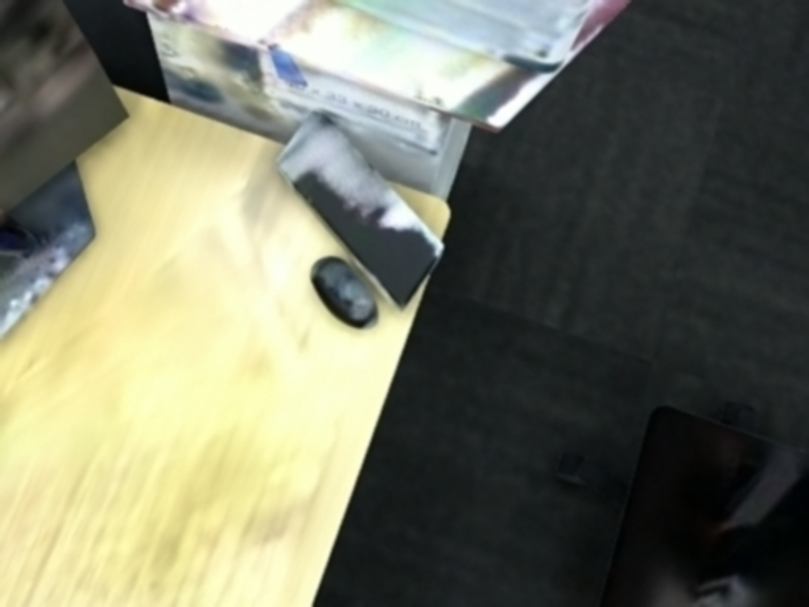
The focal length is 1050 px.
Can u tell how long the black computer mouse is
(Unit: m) 0.11
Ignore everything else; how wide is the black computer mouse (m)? 0.06
